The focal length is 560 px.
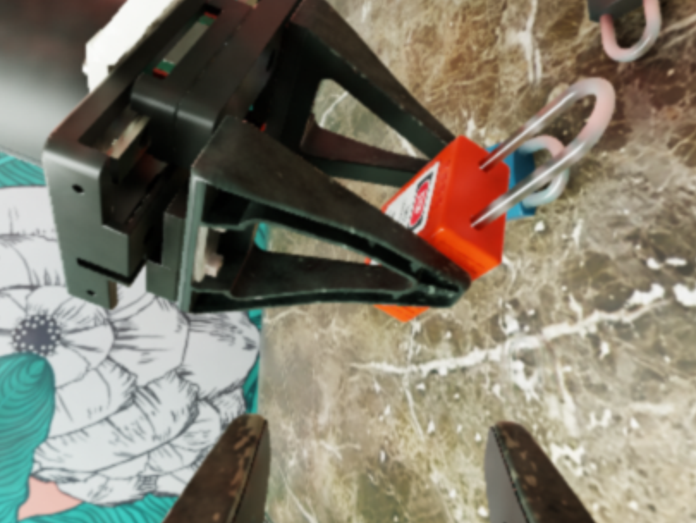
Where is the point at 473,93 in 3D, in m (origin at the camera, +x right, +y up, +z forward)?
(0.070, 0.095, 0.304)

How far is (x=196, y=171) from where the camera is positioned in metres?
0.12

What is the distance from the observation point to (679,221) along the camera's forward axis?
0.640 ft

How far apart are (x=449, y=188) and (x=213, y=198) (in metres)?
0.06

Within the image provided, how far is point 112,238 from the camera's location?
0.13 meters

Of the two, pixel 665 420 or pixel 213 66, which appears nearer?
pixel 213 66

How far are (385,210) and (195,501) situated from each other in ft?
0.42

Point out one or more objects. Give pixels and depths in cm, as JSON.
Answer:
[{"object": "red padlock", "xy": [451, 210], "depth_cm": 14.7}]

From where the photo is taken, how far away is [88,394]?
26.24 inches

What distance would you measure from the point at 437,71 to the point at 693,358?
0.22 metres

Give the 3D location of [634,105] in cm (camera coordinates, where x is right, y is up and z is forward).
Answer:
(11.1, 6.1, 20.9)

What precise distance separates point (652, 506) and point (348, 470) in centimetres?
27.2

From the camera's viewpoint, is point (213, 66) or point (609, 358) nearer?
point (213, 66)

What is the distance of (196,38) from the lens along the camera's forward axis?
0.14 meters

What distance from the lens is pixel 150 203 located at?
13.2 centimetres

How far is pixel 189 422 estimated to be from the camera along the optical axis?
28.00 inches

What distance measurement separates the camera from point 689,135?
18.9 cm
